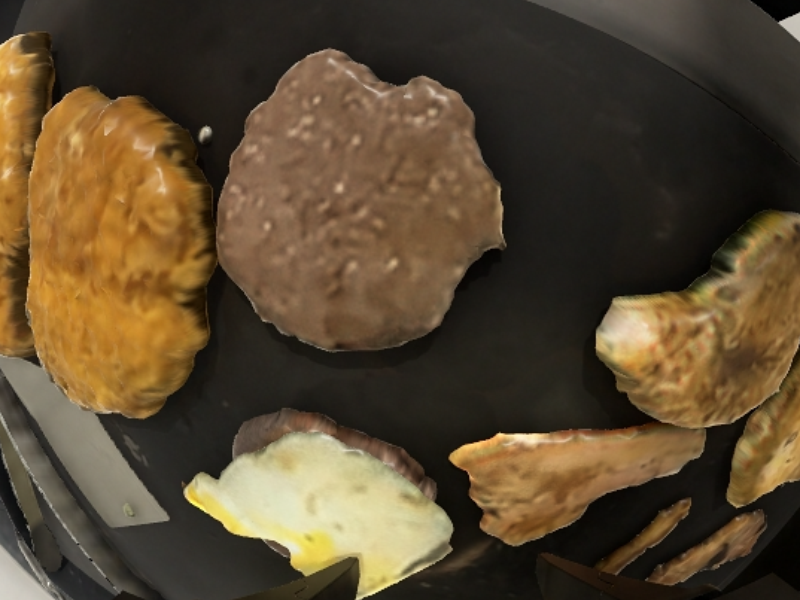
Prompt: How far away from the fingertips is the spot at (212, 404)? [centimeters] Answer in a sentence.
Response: The distance from the fingertips to the spot at (212, 404) is 12.5 cm.

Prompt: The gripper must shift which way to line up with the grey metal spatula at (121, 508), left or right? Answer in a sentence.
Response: To center on the grey metal spatula, the arm must translate left.

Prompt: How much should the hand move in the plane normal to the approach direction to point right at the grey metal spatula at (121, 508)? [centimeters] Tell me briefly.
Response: The gripper should go 23.0 cm left and 3.7 cm down.

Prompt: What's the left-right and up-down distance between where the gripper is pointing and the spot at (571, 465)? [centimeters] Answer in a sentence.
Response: To center the spot at (571, 465) on the tool axis, the gripper moves 4.8 cm right and 4.1 cm up.

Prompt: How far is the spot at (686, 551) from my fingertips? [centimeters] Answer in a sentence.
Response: From the end effector fingertips to the spot at (686, 551) it is 14.5 cm.

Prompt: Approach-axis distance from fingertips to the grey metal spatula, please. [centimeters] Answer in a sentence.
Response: For the fingertips to be even with the grey metal spatula, the arm must advance 6.0 cm.

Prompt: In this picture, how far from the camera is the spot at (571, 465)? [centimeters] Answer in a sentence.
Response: In this image, the depth of the spot at (571, 465) is roughly 14.0 cm.

